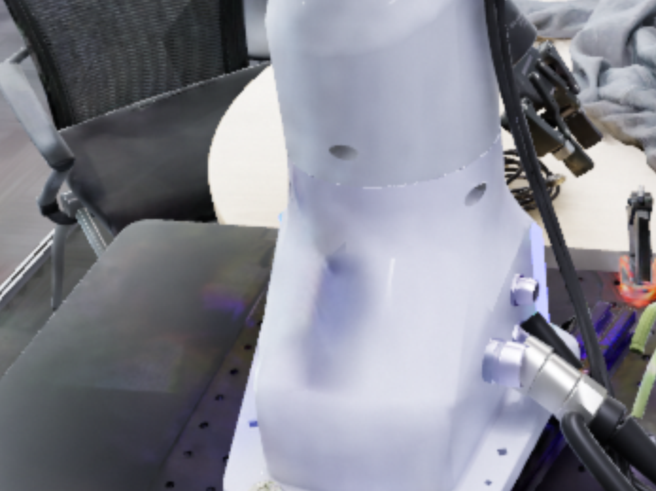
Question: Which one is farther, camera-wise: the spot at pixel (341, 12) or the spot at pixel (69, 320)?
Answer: the spot at pixel (69, 320)

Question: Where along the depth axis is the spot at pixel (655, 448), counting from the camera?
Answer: about 551 mm

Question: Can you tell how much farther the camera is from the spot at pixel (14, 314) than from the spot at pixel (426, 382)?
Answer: about 2009 mm

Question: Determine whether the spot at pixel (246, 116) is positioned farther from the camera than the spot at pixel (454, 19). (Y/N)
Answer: Y

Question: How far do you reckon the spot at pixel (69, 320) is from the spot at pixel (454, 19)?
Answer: about 432 mm

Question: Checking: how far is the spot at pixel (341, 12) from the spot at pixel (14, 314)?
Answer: about 2159 mm

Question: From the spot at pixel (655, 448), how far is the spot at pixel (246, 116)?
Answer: about 1030 mm

